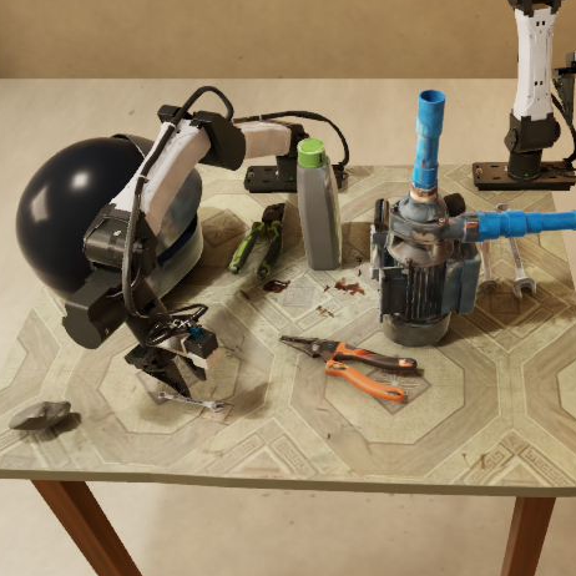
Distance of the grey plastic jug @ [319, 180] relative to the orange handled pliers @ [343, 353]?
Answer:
27.6 centimetres.
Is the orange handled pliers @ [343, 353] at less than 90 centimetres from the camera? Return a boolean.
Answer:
False
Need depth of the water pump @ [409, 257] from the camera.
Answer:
102.1 centimetres.
